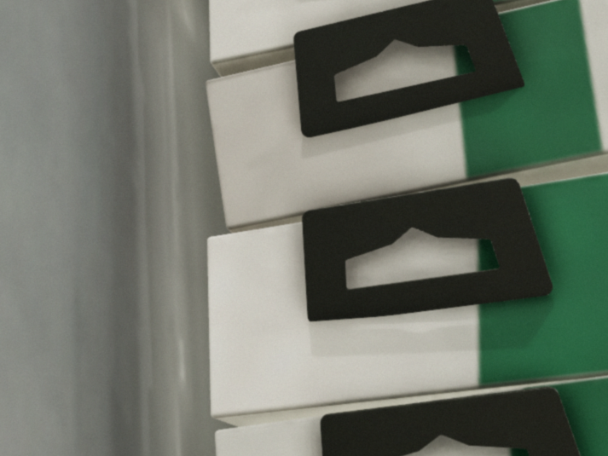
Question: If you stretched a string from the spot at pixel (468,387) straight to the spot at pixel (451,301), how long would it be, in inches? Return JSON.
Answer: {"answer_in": 0.7}

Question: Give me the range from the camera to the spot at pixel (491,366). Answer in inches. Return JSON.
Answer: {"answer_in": 7.4}

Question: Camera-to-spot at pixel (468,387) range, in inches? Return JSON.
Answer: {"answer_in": 7.4}

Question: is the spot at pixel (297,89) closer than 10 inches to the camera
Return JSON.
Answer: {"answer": true}

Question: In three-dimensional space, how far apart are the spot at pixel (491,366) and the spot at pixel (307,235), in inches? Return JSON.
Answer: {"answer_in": 1.9}

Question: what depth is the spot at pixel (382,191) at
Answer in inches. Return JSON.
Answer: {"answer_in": 8.1}

